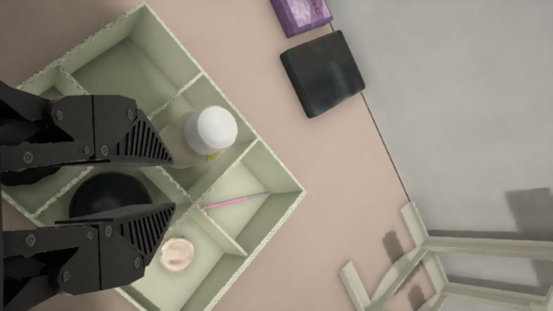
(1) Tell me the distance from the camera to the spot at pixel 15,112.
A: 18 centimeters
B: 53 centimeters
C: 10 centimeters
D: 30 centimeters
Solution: C
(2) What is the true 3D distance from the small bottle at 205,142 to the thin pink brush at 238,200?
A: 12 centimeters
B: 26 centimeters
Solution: A
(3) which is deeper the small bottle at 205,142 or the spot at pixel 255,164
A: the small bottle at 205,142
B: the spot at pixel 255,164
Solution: B
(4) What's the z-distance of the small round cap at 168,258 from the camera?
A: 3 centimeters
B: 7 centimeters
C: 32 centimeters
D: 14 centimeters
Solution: C
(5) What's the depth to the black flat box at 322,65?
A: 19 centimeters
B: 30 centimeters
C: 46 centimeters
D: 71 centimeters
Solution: C
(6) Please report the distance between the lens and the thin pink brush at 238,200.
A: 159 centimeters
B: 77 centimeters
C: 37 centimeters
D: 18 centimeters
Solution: C
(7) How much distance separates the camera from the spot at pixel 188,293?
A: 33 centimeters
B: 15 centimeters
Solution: A
